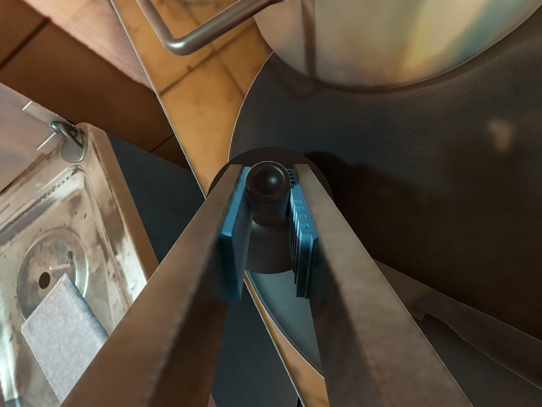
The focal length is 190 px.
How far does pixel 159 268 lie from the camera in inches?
1.20

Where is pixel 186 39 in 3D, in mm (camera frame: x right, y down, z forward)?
(-33, -65, 76)

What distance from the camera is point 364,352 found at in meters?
0.02

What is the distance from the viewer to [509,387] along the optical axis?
9.9cm

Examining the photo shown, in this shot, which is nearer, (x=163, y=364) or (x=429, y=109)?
(x=163, y=364)

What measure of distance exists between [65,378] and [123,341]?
33.1 cm

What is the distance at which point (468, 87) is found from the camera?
0.12m

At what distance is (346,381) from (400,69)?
13.9 centimetres

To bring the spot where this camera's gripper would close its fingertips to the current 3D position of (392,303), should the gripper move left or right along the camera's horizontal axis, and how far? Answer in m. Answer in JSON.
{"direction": "right", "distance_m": 0.017}

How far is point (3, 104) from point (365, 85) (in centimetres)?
37.6

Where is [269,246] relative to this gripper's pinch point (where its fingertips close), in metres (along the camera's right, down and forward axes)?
(0.000, 0.026, 0.005)

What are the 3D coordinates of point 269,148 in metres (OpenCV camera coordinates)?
(-0.001, -0.029, 0.102)

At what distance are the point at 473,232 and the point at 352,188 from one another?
0.228ft

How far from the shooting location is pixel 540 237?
10.4 cm

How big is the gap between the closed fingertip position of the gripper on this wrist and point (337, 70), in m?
0.09

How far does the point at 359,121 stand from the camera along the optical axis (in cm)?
13.6

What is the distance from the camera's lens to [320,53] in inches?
4.23

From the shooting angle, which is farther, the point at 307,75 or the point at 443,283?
the point at 307,75

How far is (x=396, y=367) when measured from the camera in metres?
0.02

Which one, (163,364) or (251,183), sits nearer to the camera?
(163,364)

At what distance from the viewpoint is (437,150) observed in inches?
4.78

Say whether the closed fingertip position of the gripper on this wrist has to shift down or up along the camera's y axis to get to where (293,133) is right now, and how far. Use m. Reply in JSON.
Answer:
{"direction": "up", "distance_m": 0.047}

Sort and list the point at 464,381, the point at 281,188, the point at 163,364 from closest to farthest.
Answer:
the point at 163,364, the point at 281,188, the point at 464,381

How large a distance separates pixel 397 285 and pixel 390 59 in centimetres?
12.2

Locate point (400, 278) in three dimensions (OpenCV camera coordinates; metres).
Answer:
(0.074, 0.043, 0.110)

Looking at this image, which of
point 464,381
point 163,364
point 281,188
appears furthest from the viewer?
point 464,381

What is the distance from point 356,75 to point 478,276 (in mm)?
134
